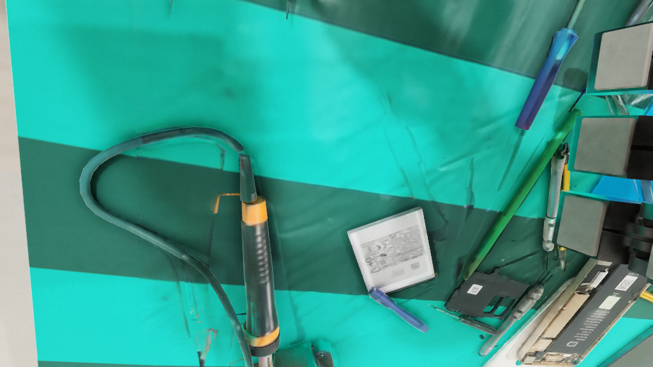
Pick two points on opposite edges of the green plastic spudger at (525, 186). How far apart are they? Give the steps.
Physical size ≈ 14.1 cm
Endpoints: (463, 278), (578, 109)
Size in the image = sqrt((578 - 463)^2 + (278 - 109)^2) = 204 px
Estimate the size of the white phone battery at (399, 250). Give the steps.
Physical size ≈ 5.2 cm
Endpoints: (359, 265), (428, 241)
Size in the image = sqrt((428 - 359)^2 + (265 - 241)^2) = 73 px
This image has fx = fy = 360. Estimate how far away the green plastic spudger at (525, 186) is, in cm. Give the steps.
Distance = focal length * physical size / size in the image = 360 * 14.1 / 204 = 24.9 cm
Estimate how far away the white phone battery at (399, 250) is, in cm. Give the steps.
Distance = focal length * physical size / size in the image = 360 * 5.2 / 73 = 25.6 cm
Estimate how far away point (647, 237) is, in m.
0.156
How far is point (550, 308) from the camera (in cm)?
31.9
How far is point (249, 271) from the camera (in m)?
0.222
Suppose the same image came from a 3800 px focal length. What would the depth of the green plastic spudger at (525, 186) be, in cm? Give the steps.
Distance = focal length * physical size / size in the image = 3800 * 14.1 / 204 = 262.6 cm
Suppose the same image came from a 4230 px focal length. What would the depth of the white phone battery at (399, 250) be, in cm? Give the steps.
Distance = focal length * physical size / size in the image = 4230 * 5.2 / 73 = 301.3 cm
